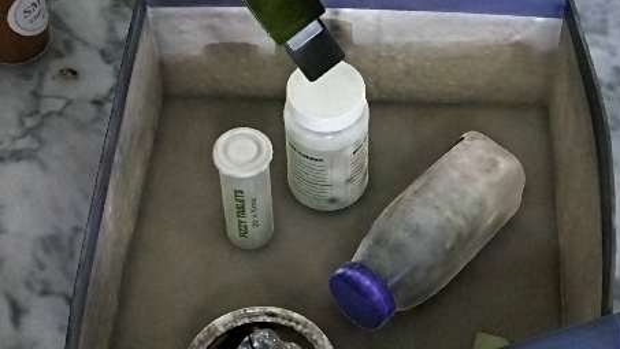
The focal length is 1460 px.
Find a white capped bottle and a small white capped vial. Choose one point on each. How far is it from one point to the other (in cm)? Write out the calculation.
White capped bottle: pixel (333, 171), depth: about 89.7 cm
Small white capped vial: pixel (242, 230), depth: about 89.4 cm
Gap in the image plane: about 6.6 cm
Depth gap = 89.7 - 89.4 = 0.3 cm
Distance = sqrt(gap in the image plane^2 + depth gap^2) = sqrt(6.6^2 + 0.3^2) = 6.6 cm
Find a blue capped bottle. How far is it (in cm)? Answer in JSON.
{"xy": [474, 196], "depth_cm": 86.3}
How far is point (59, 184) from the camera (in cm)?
94.0
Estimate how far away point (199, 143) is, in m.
0.96
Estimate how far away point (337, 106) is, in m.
0.86
